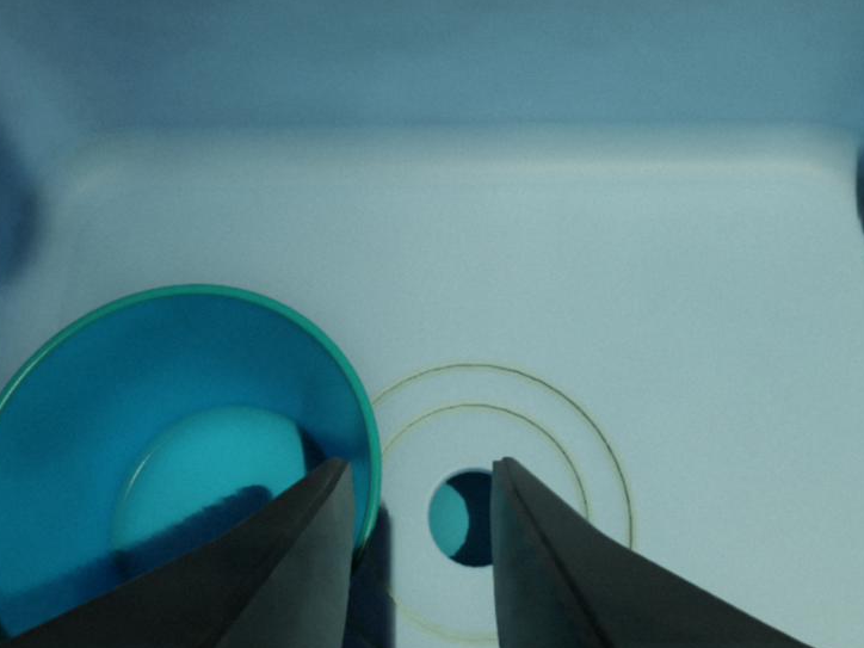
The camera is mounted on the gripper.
<question>Compute the distance along the gripper's forward axis from the finger tips to the spot at pixel (419, 353).</question>
<answer>5.5 centimeters.</answer>
<question>Sideways, where's the spot at pixel (464, 61) compared to the fingertips?</question>
<answer>Right 0.7 centimeters.</answer>
<question>how far do the fingers have to go forward to get to the spot at pixel (464, 61)</question>
<answer>8.7 centimeters.</answer>
<question>Is the spot at pixel (419, 353) within 2 centimeters of the gripper's line of approach? Write 1 for yes and 0 for no.</question>
<answer>0</answer>
